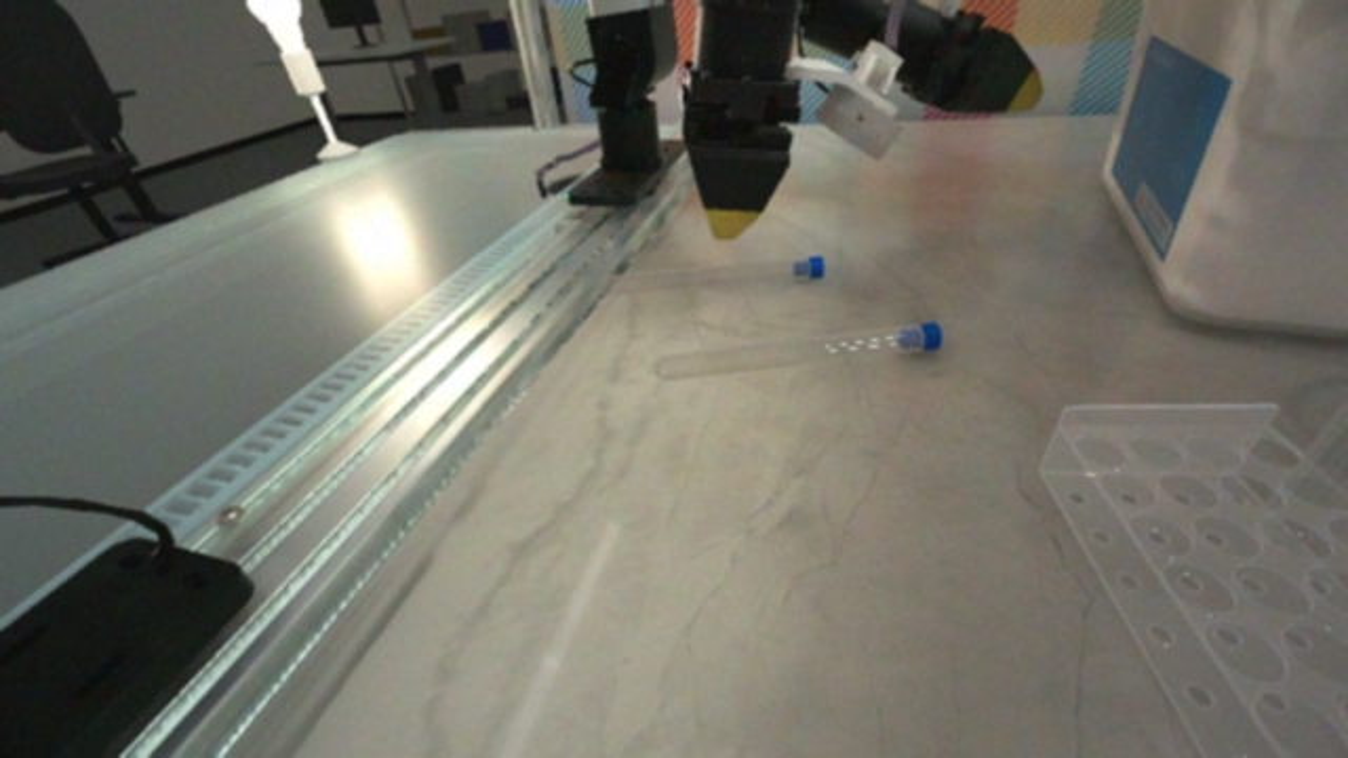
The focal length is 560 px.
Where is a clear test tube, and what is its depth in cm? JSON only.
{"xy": [734, 276], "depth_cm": 39.9}
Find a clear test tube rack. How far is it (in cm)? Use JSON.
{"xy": [1092, 453], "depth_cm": 23.2}
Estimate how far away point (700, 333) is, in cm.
36.1
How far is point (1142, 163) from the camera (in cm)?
40.2
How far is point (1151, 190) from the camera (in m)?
0.379
